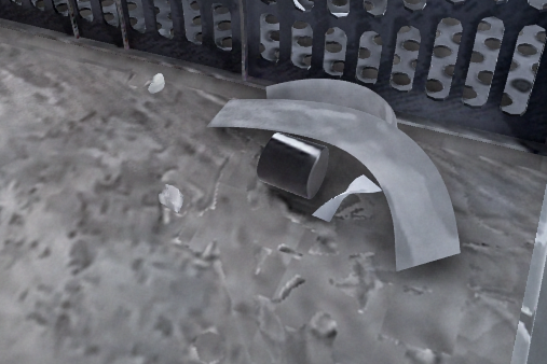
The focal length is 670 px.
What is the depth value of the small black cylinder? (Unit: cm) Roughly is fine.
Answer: 25 cm.
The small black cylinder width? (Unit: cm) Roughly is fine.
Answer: 3 cm.
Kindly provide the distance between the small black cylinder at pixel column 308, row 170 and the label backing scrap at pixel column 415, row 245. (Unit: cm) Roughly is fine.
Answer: 5 cm.
